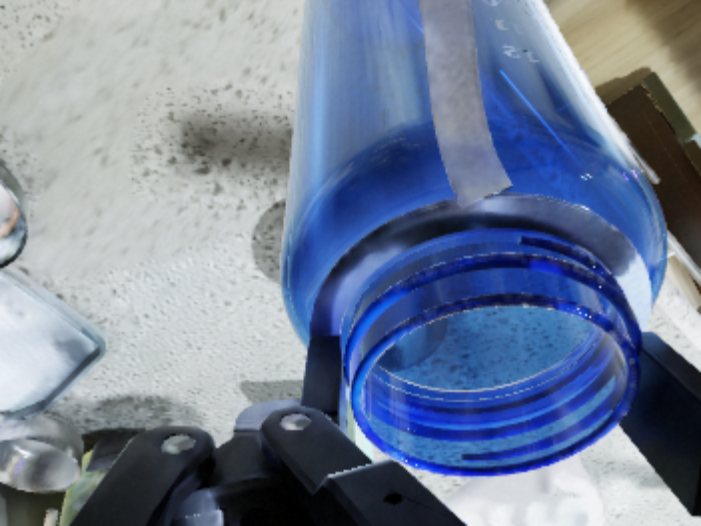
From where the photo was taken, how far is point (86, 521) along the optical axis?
0.092m

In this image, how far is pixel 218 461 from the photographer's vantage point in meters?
0.116

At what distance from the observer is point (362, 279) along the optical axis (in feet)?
0.502

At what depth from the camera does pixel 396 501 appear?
0.301 ft

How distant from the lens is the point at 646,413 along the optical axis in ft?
0.487

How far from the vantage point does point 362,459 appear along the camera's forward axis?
0.347 feet

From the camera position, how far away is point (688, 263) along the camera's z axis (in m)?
0.838

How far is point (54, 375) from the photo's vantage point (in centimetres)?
64.7

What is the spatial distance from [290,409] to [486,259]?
4.6cm

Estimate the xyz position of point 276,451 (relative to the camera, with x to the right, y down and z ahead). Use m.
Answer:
(-0.011, 0.029, 0.109)

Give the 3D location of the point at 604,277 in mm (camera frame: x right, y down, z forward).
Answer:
(51, 3, 145)
